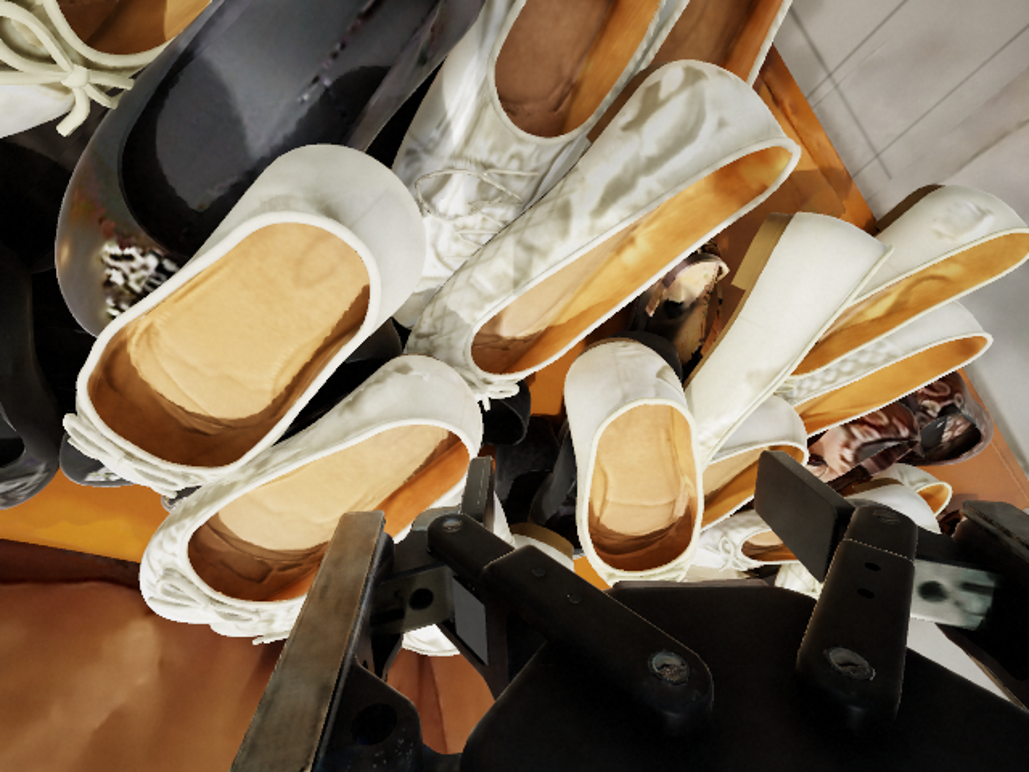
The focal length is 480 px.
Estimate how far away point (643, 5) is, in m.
0.20
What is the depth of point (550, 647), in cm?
8.0
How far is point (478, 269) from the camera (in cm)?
24.4
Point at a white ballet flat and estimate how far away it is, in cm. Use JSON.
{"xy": [635, 393], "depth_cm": 23.0}
